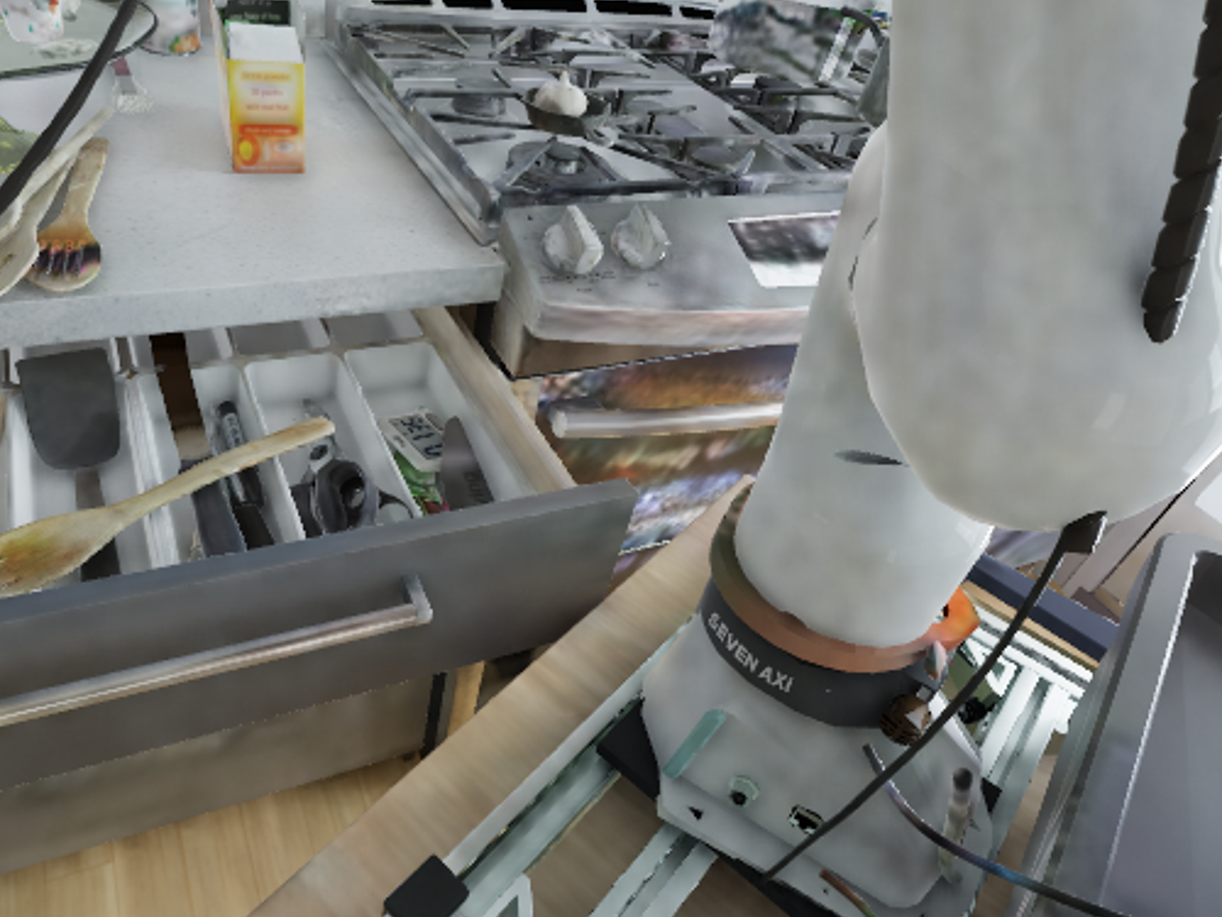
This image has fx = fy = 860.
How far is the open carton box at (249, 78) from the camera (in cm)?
82.0
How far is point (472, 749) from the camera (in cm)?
58.8
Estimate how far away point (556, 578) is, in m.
0.656
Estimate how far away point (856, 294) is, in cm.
35.6
